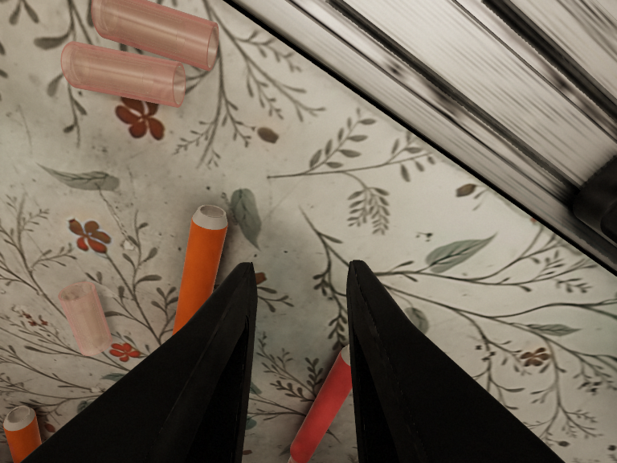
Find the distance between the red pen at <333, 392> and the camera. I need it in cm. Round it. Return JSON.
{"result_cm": 19}
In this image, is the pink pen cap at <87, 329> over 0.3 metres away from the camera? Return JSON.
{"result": false}
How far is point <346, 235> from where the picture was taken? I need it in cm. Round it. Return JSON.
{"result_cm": 16}
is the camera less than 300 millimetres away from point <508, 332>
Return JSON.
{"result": true}
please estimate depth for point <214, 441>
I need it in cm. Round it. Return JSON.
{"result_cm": 8}
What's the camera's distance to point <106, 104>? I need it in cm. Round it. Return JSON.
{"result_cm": 13}
